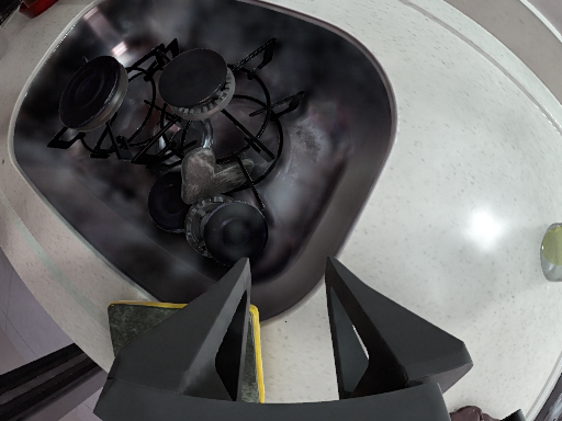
(1) Judge whether the large burner cap at pixel <85, 84> lies more than 44 cm away from the camera.
Solution: nope
(2) Tell me the distance from the viewpoint to the stove grate at pixel <59, 144>. Answer in cm.
Solution: Its depth is about 25.2 cm.
(3) Please determine whether point <251, 231> is closer to the camera than point <152, 360>.
Solution: nope
(4) Need to know if point <423, 286> is further from the camera than point <203, 101>.
Solution: nope
(5) Estimate depth: point <503, 90>. Answer in cm.
Solution: Roughly 18.7 cm from the viewpoint.
(6) What is the distance between the camera and point <10, 239>, in cm?
Solution: Close to 16.9 cm.
(7) If I drew a straight line from the stove grate at pixel <59, 144> to point <503, 90>, how long would it be, in cm?
Solution: 56.0 cm
